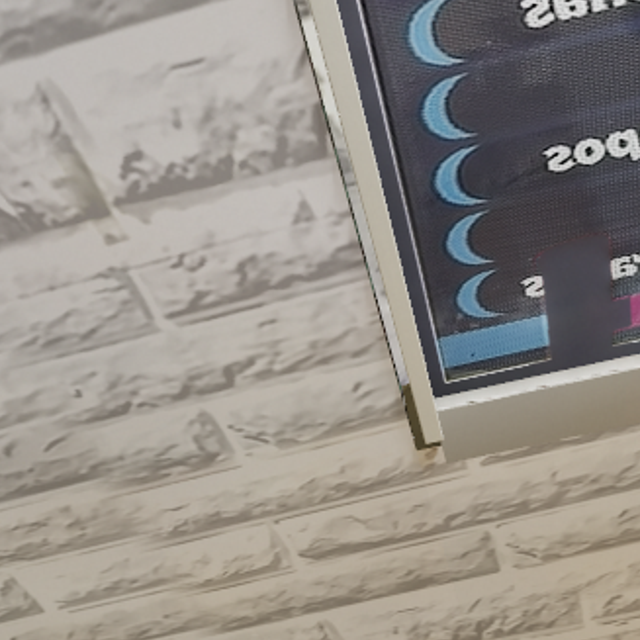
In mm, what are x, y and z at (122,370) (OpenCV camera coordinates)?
(-111, 29, 655)

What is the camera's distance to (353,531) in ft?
2.606

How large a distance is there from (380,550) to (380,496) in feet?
0.216

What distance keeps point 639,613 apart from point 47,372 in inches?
20.55

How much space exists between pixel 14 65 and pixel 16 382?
0.210 meters

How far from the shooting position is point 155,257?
596 mm

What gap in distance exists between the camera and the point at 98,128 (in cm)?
53.5

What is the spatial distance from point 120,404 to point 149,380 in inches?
1.04

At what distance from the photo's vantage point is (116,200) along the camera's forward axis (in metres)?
0.567

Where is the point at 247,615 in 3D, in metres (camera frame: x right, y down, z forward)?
(-0.054, 0.218, 0.860)

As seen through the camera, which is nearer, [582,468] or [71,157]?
[71,157]

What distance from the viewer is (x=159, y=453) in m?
0.711

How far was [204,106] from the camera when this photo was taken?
53.3cm

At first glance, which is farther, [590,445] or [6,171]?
[590,445]

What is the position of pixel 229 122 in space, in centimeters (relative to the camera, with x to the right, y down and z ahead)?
(-4.2, -9.2, 54.1)

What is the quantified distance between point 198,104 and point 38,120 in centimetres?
7.3

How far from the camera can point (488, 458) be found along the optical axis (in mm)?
750

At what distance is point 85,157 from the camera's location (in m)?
0.546

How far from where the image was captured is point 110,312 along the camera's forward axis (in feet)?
2.036

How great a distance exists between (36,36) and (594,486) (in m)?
0.479
